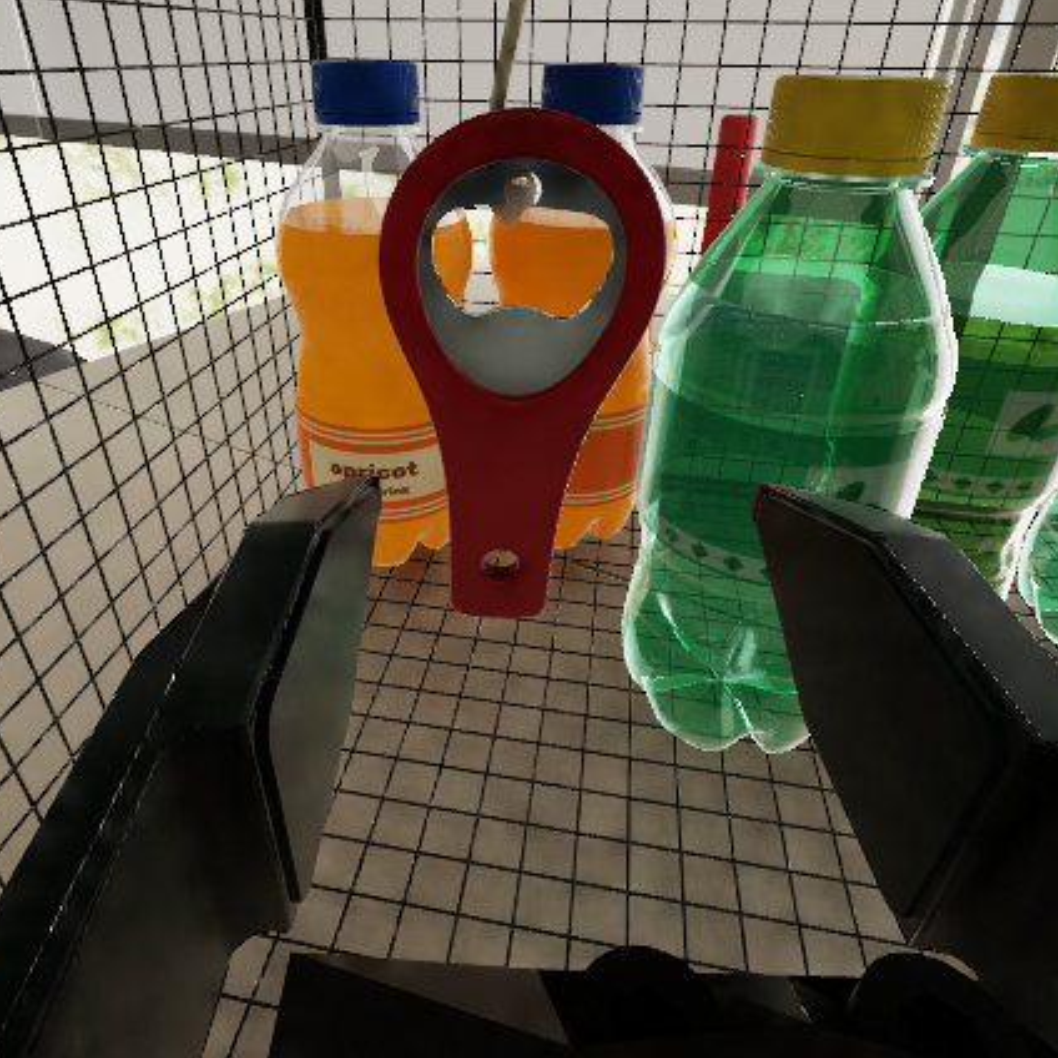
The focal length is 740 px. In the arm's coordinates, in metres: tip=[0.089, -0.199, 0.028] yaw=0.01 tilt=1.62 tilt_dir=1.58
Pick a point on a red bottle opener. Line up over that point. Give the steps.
Red bottle opener: pixel (477, 373)
Where the gripper would land: (527, 964)
Gap right in the picture ≈ -0.014 m
Gap up in the picture ≈ 0.031 m
Picture right, in the arm's axes = (cos(yaw), sin(yaw)) = (cos(0.01), sin(0.01)) = (1.000, 0.010)
Picture up, in the arm's axes = (-sin(yaw), cos(yaw)) = (-0.010, 1.000)
Move = gap right × picture right + gap up × picture up = -0.014 × (1.000, 0.010) + 0.031 × (-0.010, 1.000) = (-0.014, 0.031) m
New position = tip + move = (0.089, -0.199) + (-0.014, 0.031) = (0.075, -0.168) m
Distance to move = √((-0.014)² + 0.031²) = 0.034 m
Lined up before moving (within 0.02 m)? 0.034 ≥ 0.02, so no
